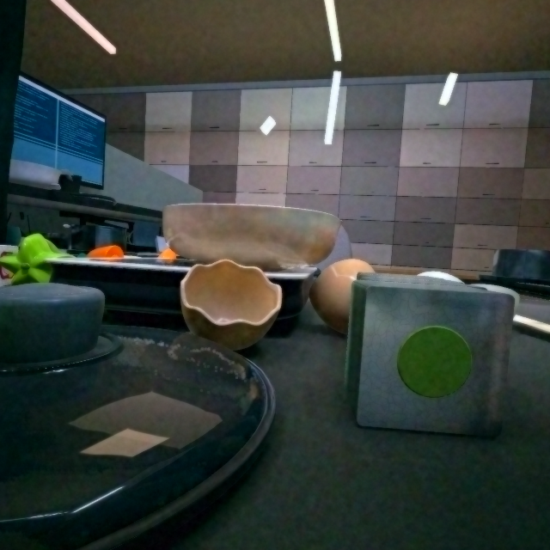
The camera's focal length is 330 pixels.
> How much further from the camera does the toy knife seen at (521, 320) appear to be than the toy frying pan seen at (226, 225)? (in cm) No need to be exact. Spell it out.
six centimetres
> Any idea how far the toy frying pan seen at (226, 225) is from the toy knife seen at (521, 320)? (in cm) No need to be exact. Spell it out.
twenty-one centimetres
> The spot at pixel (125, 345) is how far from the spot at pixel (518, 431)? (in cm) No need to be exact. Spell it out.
eleven centimetres
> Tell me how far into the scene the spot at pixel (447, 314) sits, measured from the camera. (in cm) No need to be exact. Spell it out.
eight centimetres
